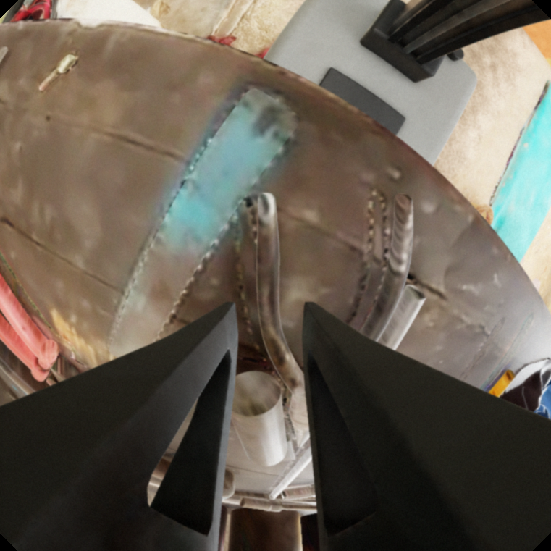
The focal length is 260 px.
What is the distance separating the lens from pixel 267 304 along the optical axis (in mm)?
85

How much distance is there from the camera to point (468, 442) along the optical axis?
0.014 meters

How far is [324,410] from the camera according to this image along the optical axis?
57 millimetres

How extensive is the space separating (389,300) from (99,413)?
88mm

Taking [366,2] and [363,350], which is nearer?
[363,350]

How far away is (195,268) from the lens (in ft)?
0.284

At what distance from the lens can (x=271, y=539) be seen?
20.2cm

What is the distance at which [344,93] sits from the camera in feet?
1.419

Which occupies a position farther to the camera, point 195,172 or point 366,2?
point 366,2

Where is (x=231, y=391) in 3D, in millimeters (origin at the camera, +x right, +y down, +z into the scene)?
(-12, 32, 66)

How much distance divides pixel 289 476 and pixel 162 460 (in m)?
0.102

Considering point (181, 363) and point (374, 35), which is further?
point (374, 35)

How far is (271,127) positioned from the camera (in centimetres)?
6.6

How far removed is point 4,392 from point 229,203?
0.304 metres

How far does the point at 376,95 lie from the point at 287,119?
53.9 cm

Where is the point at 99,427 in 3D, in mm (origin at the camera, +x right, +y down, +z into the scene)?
(-16, 14, 17)

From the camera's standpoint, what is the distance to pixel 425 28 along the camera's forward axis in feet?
0.757
